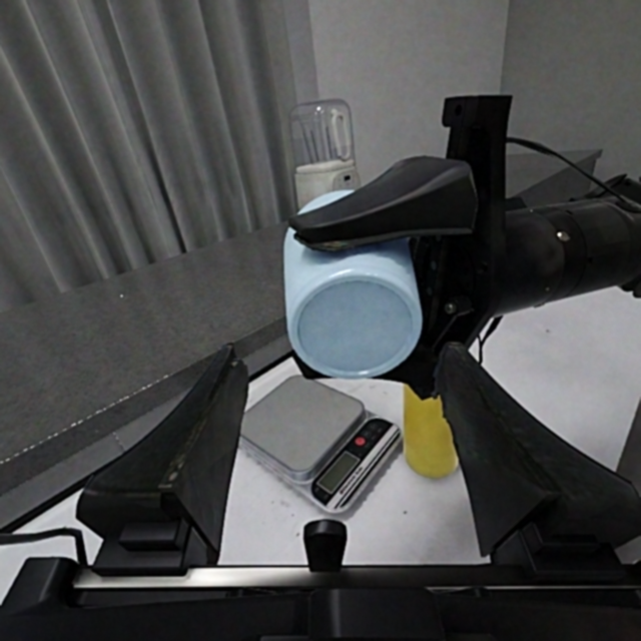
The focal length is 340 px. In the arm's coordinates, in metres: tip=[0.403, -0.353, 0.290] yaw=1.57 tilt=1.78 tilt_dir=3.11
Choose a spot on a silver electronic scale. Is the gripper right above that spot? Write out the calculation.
Silver electronic scale: pixel (281, 424)
Going straight down, the gripper lands at: (377, 635)
Offset right in the image ≈ -0.094 m
Offset up in the image ≈ 0.209 m
Image right, in the arm's axes = (cos(yaw), sin(yaw)) = (cos(1.57), sin(1.57)) = (0.001, 1.000)
Image up, in the arm's axes = (-sin(yaw), cos(yaw)) = (-1.000, 0.001)
Move = offset right × image right + offset up × image up = -0.094 × (0.001, 1.000) + 0.209 × (-1.000, 0.001) = (-0.209, -0.094) m
Goal = tip + move = (0.403, -0.353) + (-0.209, -0.094) = (0.194, -0.447) m
Length of the move = √((-0.209)² + (-0.094)²) = 0.229 m
Lined up (within 0.02 m)? 0.229 ≥ 0.02, so no
